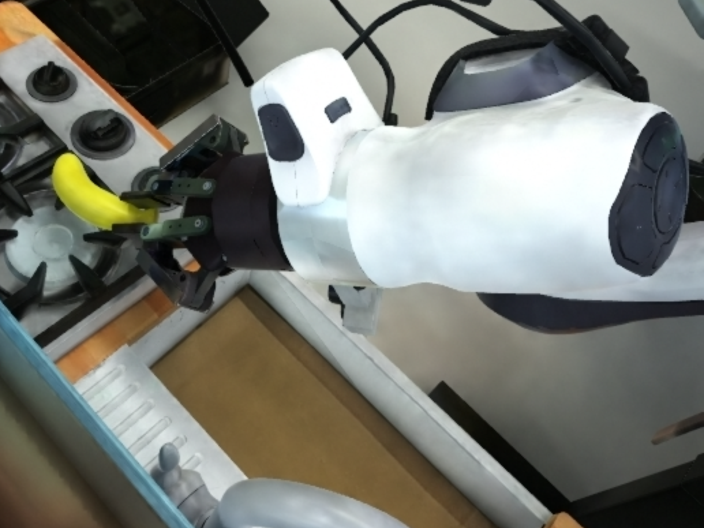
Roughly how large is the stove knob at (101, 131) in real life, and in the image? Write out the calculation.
Physical span ≈ 4.2 cm
Edges: (82, 142), (123, 121)
Span in the image = √((123 - 82)² + (142 - 121)²) = 46 px
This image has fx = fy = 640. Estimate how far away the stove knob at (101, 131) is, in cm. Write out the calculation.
Depth = focal length × physical span / span in the image = 640 × 4.2 / 46 = 58.4 cm
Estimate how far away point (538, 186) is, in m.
0.259
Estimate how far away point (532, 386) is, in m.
1.175
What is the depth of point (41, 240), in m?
0.525
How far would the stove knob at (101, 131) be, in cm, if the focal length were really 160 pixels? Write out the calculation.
Depth = focal length × physical span / span in the image = 160 × 4.2 / 46 = 14.6 cm
